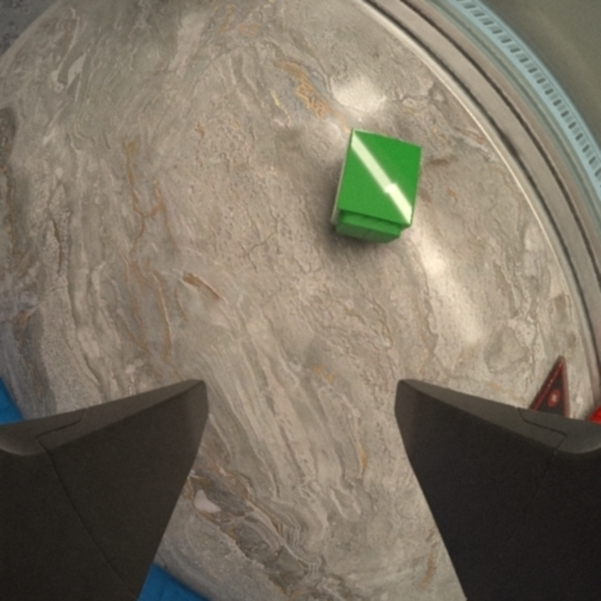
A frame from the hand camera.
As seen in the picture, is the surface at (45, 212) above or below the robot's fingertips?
The surface at (45, 212) appears above the robot's fingertips in the picture.
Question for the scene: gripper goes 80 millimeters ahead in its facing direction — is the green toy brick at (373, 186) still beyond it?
No.
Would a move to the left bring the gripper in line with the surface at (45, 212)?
Yes.
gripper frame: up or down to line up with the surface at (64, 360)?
You'd move down.
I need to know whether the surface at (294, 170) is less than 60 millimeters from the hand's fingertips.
No.
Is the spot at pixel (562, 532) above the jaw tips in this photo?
No.
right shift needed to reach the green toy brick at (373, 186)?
Yes.
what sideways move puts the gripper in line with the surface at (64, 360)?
Looks like 0.167 meters to the left.
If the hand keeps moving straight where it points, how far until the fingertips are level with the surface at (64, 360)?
0.080 meters more.
